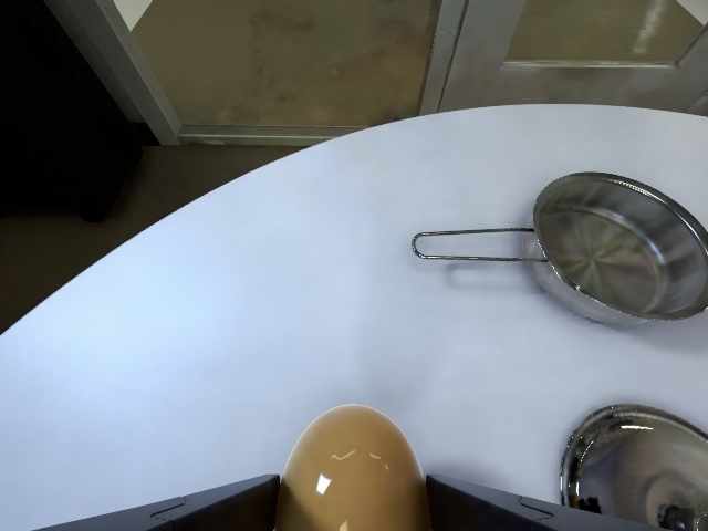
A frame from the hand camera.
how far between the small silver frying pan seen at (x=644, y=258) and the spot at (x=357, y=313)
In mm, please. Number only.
188
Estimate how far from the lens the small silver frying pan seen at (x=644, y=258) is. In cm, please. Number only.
19.6
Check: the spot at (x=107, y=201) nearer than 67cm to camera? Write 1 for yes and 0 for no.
0
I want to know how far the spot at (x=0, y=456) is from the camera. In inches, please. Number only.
5.6
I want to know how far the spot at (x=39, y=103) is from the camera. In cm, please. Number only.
80.2
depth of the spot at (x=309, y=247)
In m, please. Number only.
0.199
